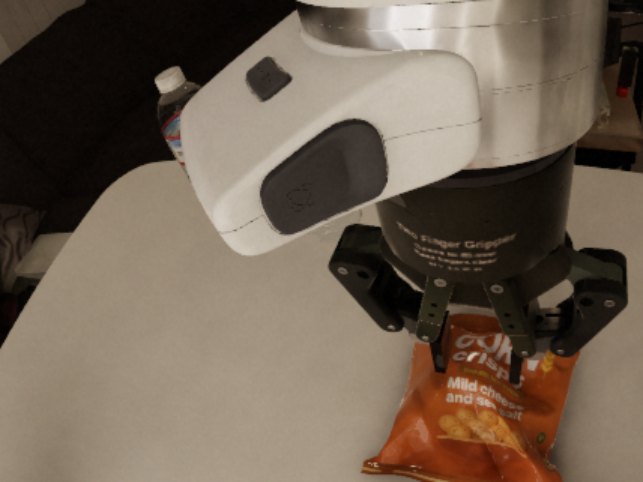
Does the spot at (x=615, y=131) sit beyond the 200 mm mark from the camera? Yes
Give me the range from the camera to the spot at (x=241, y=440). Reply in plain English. The image puts the spot at (x=241, y=440) at a depth of 374 mm.
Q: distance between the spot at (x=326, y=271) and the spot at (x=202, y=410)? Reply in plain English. The distance separating the spot at (x=326, y=271) and the spot at (x=202, y=410) is roughly 180 mm.
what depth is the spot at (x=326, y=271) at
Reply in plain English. The image puts the spot at (x=326, y=271) at a depth of 475 mm.
